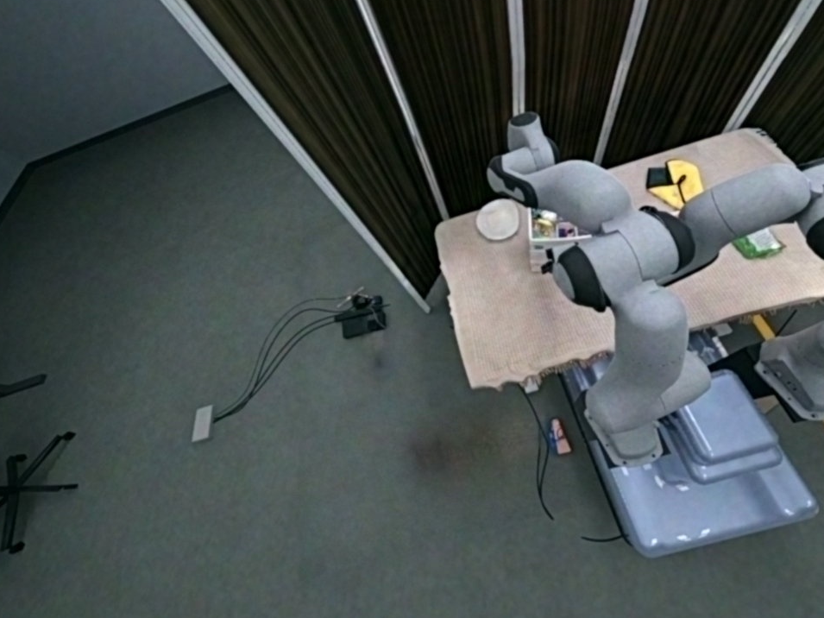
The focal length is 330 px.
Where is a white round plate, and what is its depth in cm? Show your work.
Location: (488, 223)
Endpoints: (476, 219), (518, 219)
Size in pixels = 518 − 476 = 42 px
Physical size ≈ 17.8 cm
Depth = focal length × physical size / size in pixels = 330 × 17.8 / 42 = 139.9 cm
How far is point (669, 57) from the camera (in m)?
1.330
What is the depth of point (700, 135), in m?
1.514
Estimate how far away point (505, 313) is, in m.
1.203
